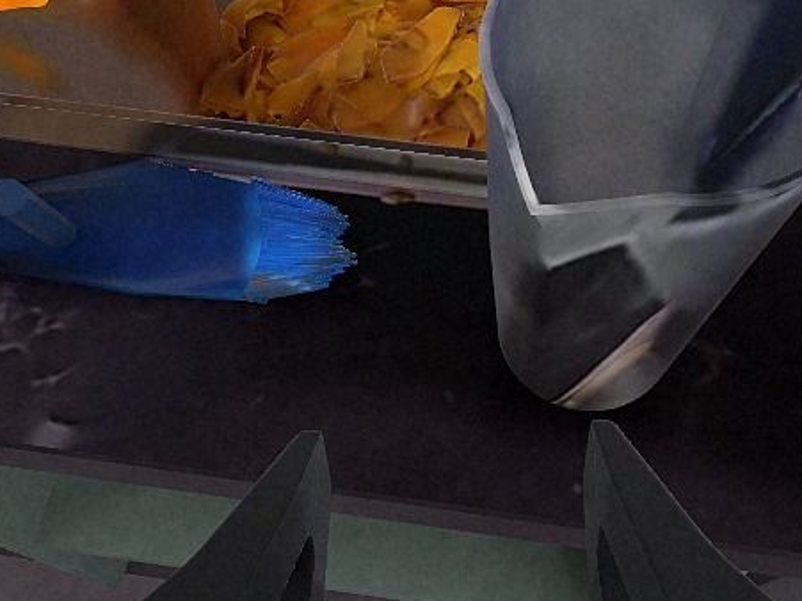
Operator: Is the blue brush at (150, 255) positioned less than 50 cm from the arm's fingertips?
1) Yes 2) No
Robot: 1)
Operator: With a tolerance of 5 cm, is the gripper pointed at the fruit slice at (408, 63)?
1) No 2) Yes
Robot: 1)
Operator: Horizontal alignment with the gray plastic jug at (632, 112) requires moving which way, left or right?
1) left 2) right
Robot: 2)
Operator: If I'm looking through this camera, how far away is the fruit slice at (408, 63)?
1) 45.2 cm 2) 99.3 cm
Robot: 1)
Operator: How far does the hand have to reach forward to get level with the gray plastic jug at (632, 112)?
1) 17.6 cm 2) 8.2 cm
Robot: 1)
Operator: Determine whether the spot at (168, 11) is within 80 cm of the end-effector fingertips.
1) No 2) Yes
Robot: 2)
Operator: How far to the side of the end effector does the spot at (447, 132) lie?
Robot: Left by 1.1 cm.
